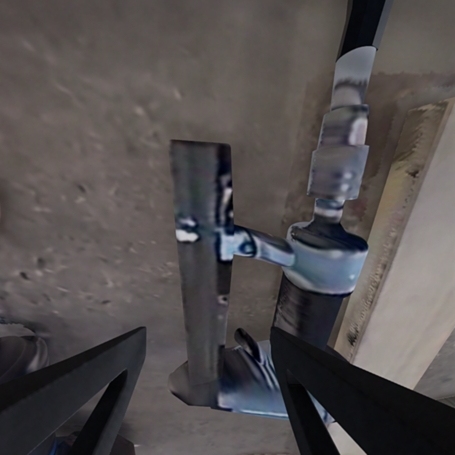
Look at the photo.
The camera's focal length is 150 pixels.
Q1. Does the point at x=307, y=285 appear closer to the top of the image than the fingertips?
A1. yes

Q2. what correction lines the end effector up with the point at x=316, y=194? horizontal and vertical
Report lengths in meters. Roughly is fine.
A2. right 0.06, then up 0.07

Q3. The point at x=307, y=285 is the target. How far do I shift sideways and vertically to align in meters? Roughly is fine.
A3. right 0.06, then up 0.02

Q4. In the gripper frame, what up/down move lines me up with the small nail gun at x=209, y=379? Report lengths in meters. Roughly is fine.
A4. down 0.07

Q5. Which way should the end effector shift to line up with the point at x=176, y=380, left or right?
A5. left

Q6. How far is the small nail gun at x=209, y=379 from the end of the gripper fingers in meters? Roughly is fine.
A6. 0.09

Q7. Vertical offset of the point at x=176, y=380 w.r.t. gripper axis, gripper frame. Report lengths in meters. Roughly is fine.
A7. down 0.08

